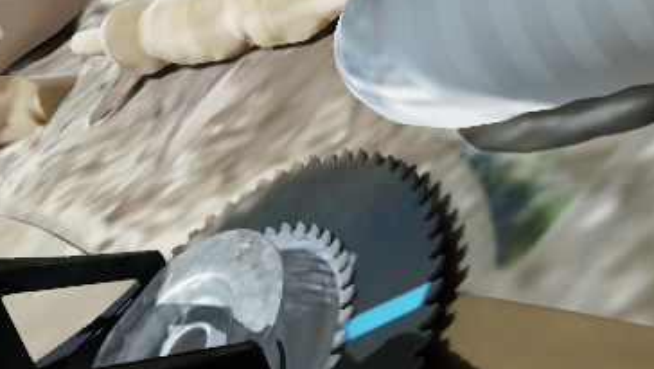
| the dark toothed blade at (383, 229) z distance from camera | 45.0 cm. |
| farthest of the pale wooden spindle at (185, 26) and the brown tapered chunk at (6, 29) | The brown tapered chunk. |
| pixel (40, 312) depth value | 59.7 cm. |
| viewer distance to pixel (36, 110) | 77.6 cm. |
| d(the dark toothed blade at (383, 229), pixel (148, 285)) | 9.8 cm. |
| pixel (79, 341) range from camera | 49.8 cm. |
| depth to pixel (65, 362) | 49.5 cm. |
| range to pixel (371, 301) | 43.1 cm. |
